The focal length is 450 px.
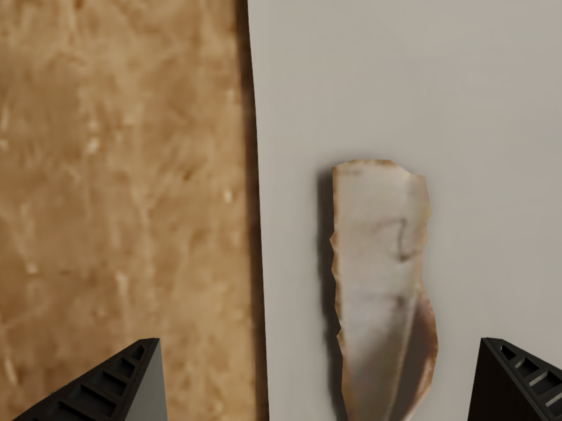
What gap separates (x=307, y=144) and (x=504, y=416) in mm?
102

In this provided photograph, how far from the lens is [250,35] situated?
0.516 feet

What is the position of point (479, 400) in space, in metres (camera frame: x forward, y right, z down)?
(0.100, 0.043, 0.042)

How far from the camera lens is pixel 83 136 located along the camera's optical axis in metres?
0.162

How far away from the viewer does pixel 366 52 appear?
159mm

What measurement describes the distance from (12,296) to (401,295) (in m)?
0.142

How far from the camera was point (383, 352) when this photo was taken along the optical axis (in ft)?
0.533

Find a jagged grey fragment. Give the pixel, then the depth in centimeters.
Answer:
(370, 326), 16.2 centimeters

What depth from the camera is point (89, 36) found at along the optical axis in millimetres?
160

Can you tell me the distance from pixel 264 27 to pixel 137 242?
89 millimetres

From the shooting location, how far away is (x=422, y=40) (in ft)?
0.520

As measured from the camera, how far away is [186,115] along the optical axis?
162 millimetres

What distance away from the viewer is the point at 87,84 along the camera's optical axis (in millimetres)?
161

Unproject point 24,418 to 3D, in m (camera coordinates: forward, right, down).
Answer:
(0.076, -0.043, 0.035)

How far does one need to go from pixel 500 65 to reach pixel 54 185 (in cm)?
16.4
